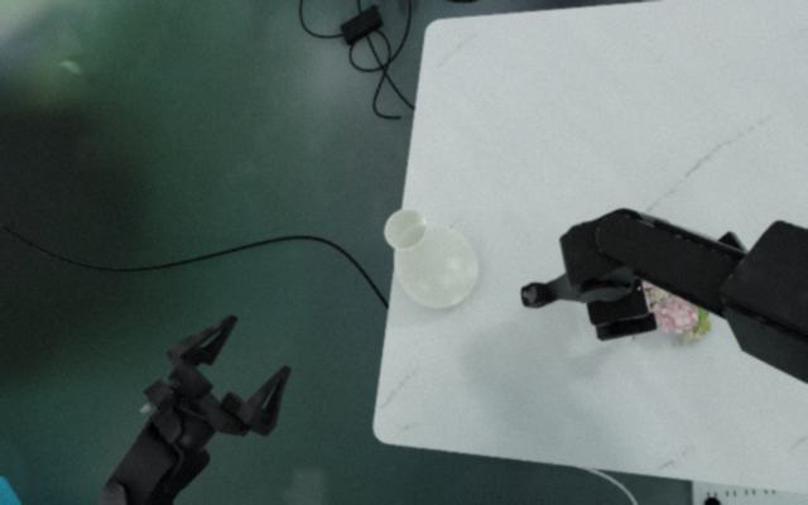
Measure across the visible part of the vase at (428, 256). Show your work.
True size: about 10.9 cm
Endpoints: (409, 295), (444, 226)
Size in the image = sqrt((444 - 409)^2 + (295 - 226)^2) = 77 px
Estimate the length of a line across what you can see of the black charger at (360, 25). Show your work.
True size: about 12.8 cm
Endpoints: (343, 36), (379, 14)
Size in the image = sqrt((379 - 343)^2 + (36 - 14)^2) = 42 px
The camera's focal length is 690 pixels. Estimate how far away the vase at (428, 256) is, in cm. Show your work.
Distance = focal length * true size / size in the image = 690 * 10.9 / 77 = 97.7 cm
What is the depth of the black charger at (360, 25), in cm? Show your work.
Distance = focal length * true size / size in the image = 690 * 12.8 / 42 = 210.3 cm
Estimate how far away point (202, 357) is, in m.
0.86
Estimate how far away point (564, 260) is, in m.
0.73
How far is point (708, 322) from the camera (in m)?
0.88
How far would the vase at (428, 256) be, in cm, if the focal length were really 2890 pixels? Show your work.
Distance = focal length * true size / size in the image = 2890 * 10.9 / 77 = 409.1 cm
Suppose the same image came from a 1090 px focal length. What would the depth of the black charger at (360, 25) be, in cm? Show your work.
Distance = focal length * true size / size in the image = 1090 * 12.8 / 42 = 332.2 cm
